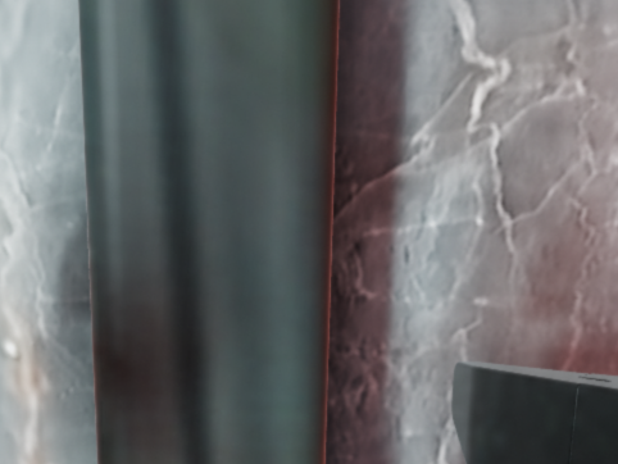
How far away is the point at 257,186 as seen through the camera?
168 millimetres

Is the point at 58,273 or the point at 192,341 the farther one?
the point at 58,273

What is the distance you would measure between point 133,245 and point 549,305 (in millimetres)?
87

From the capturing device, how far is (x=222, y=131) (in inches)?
6.50

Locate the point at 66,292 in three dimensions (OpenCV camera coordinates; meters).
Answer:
(-0.048, 0.012, 0.201)

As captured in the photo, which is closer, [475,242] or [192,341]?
[192,341]

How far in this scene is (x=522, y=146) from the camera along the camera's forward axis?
0.200 metres

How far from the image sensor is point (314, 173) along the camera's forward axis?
169mm

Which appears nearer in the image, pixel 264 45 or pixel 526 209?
pixel 264 45

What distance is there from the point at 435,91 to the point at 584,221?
0.039m

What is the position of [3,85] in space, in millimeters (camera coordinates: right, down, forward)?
(-57, -27, 190)

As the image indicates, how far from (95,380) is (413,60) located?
82 millimetres

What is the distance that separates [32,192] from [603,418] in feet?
0.381

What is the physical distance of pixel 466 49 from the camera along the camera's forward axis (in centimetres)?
19.4

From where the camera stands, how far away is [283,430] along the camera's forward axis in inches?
7.08

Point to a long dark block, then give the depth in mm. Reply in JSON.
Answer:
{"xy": [203, 350], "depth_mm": 175}

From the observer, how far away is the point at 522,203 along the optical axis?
0.203 m

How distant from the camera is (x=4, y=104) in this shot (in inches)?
7.51
